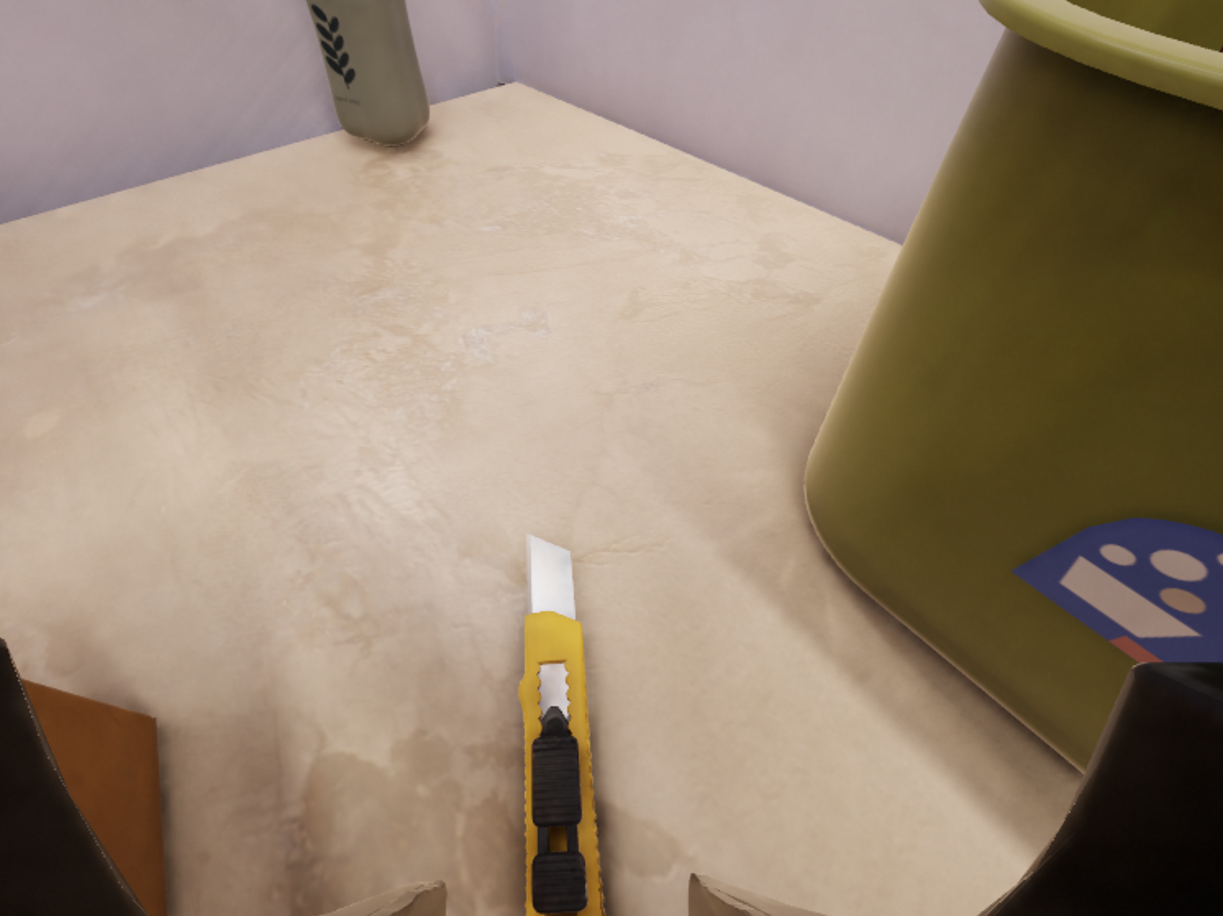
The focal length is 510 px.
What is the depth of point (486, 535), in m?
0.213
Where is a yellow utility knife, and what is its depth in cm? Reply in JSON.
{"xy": [550, 692], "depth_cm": 17.0}
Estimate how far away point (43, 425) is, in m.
0.254
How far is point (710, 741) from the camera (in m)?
0.165
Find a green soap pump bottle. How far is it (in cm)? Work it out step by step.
Position in the image: (369, 15)
Edge pixels: (319, 45), (409, 22)
Size in the image = sqrt((409 - 319)^2 + (45 - 22)^2) = 93 px
Physical size: about 7.4 cm
Depth = focal length * physical size / size in the image = 510 * 7.4 / 93 = 40.6 cm
